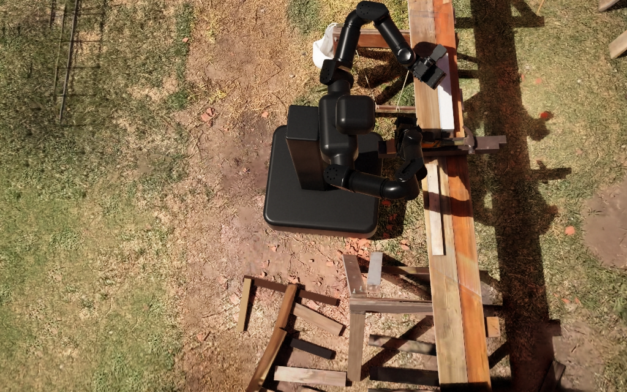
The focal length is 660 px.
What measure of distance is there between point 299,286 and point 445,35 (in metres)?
1.55

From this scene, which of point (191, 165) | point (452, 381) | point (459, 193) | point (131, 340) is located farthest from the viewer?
point (191, 165)

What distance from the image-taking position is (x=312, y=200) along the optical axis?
3566 mm

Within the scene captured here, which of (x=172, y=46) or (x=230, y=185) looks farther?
(x=172, y=46)

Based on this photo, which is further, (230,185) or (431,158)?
(230,185)

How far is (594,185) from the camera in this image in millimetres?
3748

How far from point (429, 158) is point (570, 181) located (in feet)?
3.62

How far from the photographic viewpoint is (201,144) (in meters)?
3.96

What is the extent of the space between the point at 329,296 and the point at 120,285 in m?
1.19

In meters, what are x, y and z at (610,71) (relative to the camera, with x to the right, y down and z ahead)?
(1.760, -0.738, 3.929)

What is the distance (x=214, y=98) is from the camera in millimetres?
4042

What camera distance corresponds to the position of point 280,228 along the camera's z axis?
11.831 feet

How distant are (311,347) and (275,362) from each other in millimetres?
221

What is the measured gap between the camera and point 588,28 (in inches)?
157.58

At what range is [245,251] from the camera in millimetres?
3775

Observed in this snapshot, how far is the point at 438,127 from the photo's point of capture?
318.9cm

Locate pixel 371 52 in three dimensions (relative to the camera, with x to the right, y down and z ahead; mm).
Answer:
(354, -874, 4059)
